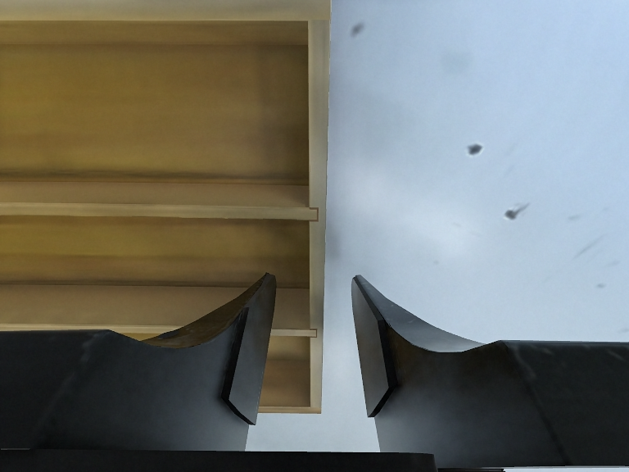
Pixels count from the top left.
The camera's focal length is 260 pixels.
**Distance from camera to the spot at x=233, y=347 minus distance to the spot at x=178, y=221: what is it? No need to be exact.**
-6 cm

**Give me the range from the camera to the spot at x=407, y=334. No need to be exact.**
7 cm

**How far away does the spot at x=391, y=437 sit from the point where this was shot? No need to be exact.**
9 cm

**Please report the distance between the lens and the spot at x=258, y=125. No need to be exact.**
13 cm

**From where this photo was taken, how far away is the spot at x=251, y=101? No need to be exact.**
12 cm

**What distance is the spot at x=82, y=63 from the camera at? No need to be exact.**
12 cm

